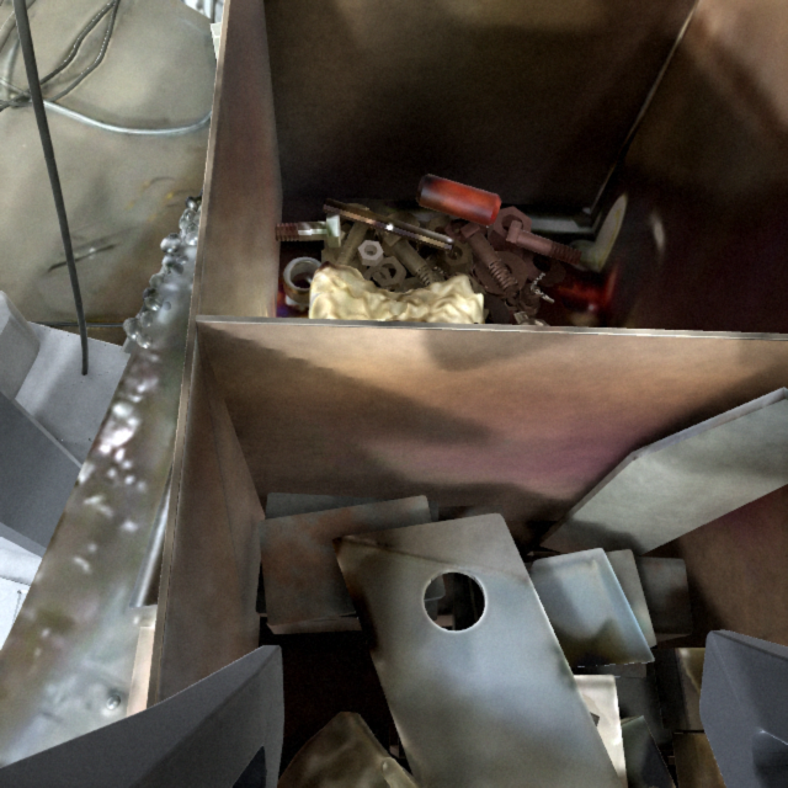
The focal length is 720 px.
The gripper is lined up with the metal plate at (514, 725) once it moves 18 mm right and 64 mm down.
In the gripper's forward direction, the gap from the tips to the metal plate measures 74 mm.
The up/down offset of the surface at (224, 384) from the tool axis, in the end effector's frame, is 30 mm up.
